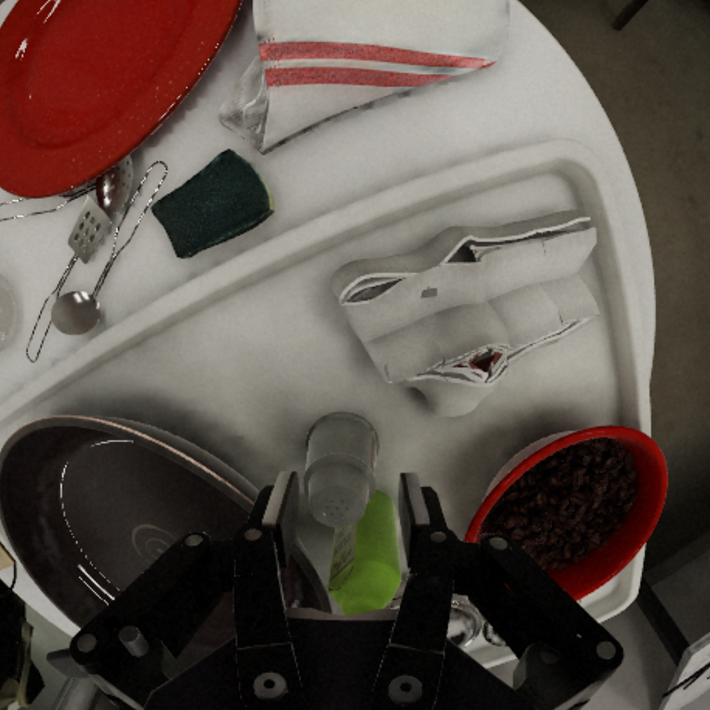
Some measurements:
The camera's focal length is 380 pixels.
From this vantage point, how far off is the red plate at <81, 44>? approximately 17 centimeters
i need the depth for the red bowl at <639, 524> approximately 21 centimeters
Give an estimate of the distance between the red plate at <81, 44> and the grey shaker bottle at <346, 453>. approximately 36 centimeters
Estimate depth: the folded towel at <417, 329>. approximately 20 centimeters
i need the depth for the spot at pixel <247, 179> approximately 19 centimeters
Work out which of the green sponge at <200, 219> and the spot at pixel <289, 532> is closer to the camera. the spot at pixel <289, 532>
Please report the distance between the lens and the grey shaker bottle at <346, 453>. approximately 20 centimeters
